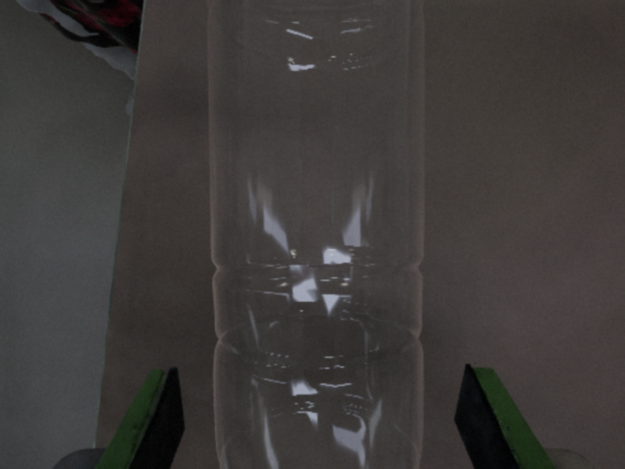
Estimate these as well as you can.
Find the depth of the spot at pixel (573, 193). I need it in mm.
176
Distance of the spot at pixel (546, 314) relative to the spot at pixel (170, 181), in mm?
176
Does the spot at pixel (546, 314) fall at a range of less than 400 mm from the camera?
yes
